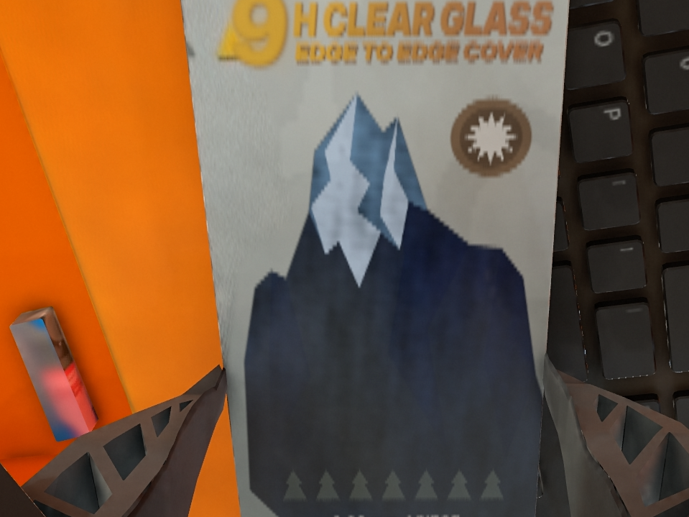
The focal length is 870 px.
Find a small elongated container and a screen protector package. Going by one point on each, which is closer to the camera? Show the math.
Small elongated container: pixel (76, 414), depth ≈ 43.8 cm
Screen protector package: pixel (346, 217), depth ≈ 18.5 cm
Comparison: 18.5 < 43.8
Answer: screen protector package
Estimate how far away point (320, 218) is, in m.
0.18
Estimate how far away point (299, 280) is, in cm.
19.1
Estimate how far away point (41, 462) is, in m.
0.46
